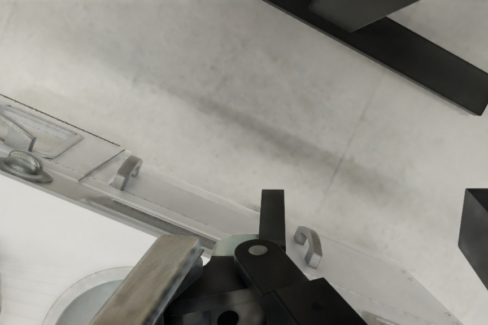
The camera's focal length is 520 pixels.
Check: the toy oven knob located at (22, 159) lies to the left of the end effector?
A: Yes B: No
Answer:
A
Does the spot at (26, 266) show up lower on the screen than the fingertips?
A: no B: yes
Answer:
B
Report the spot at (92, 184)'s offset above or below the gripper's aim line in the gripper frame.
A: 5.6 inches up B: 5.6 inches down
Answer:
B
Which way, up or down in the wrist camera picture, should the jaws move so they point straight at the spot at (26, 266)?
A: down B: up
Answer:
A
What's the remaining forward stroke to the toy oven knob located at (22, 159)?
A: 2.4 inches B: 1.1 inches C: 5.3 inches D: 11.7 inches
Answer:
D
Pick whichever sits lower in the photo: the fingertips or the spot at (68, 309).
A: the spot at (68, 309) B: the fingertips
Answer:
A
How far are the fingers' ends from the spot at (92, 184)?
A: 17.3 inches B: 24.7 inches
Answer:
A
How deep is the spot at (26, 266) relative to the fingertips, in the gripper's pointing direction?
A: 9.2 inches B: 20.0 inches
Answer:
A
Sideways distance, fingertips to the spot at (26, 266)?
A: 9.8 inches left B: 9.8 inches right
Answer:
A
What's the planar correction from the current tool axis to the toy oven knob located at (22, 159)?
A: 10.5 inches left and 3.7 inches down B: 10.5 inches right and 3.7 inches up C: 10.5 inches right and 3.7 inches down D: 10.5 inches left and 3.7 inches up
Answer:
A
